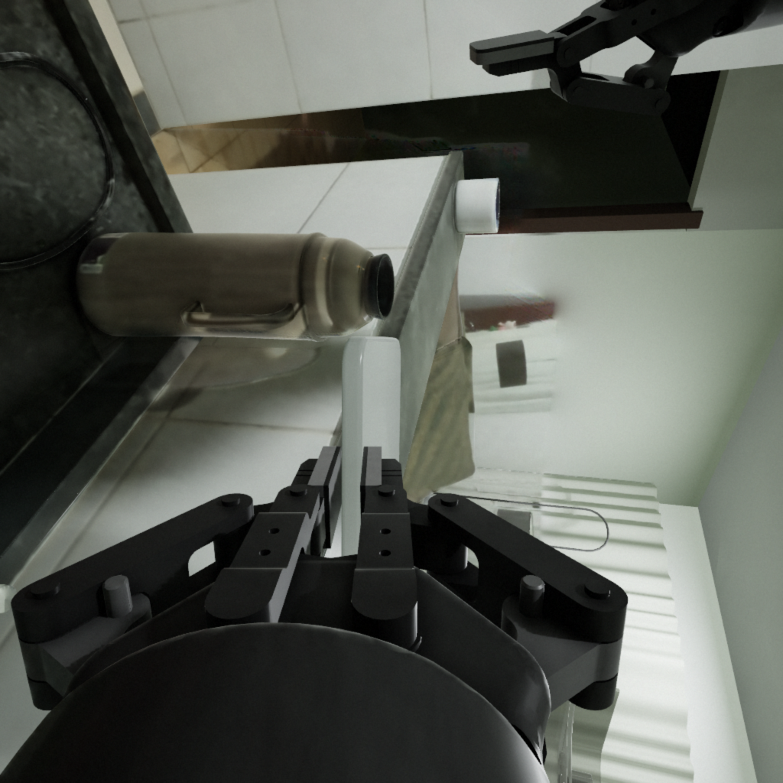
**How far are the pincers' tips from the beige thermos flask near (289, 277) (cm)? No need to be exact. Return JSON.**
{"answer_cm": 28}

